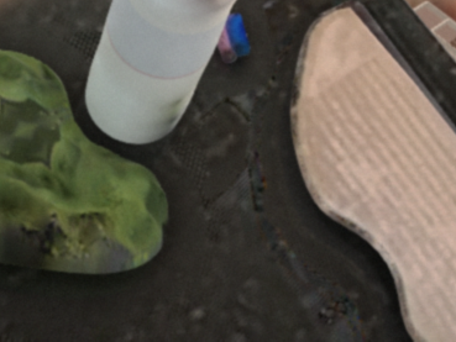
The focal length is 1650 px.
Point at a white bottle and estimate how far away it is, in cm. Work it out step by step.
Position in the image: (178, 20)
Edge pixels: (111, 3), (216, 45)
Span in the image = √((216 − 111)² + (45 − 3)²) = 113 px
True span ≈ 6.1 cm
Depth = focal length × true span / span in the image = 1650 × 6.1 / 113 = 89.1 cm
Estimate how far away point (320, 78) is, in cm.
102.0
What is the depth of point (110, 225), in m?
0.929
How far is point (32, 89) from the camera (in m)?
0.960
